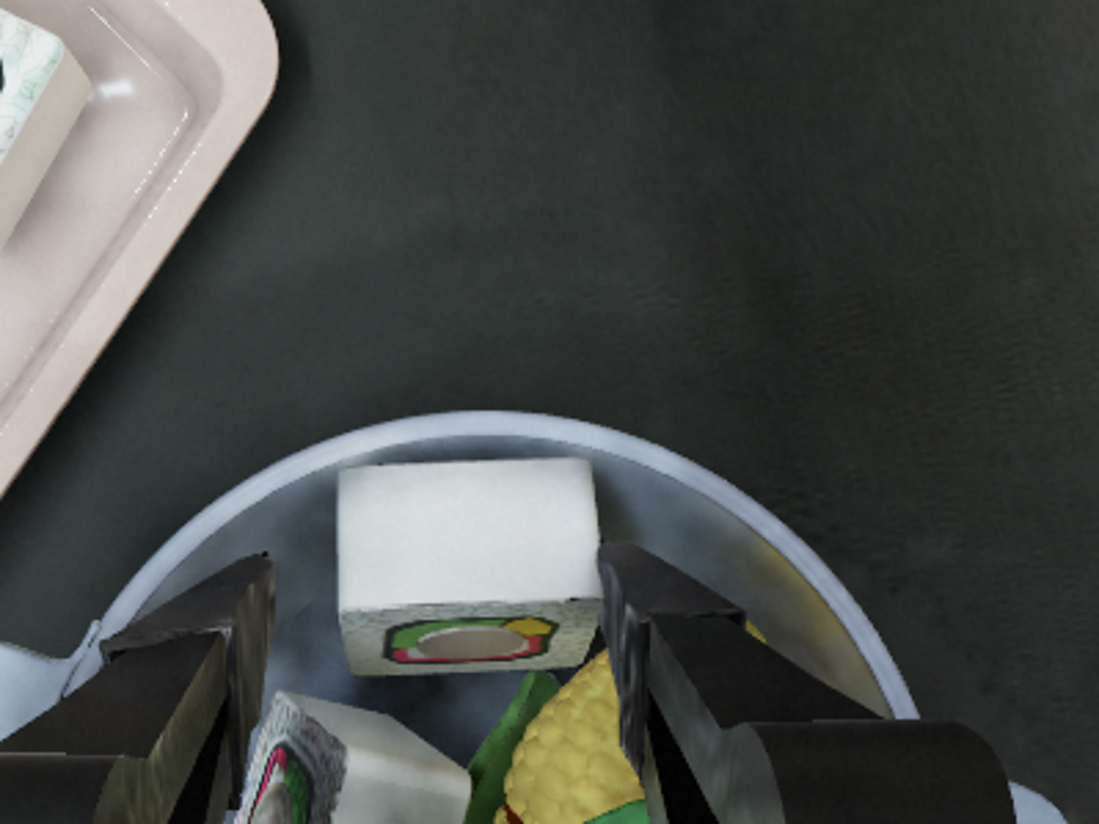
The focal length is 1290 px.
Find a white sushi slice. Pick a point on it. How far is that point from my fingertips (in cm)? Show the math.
Where the fingertips would meet: pixel (435, 588), depth ≈ 18.8 cm
White sushi slice: pixel (472, 533), depth ≈ 18.0 cm
Ahead = object depth - fingertip depth = 18.0 - 18.8 = -0.8 cm
Right of the fingertips ≈ 0.5 cm
Down from the fingertips ≈ -1.0 cm
Total distance = sqrt(ahead^2 + right^2 + down^2) = sqrt((-0.8)^2 + 0.5^2 + (-1.0)^2) = 1.4 cm
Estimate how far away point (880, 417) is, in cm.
23.3
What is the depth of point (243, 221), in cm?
23.3
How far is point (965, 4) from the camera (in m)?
0.248
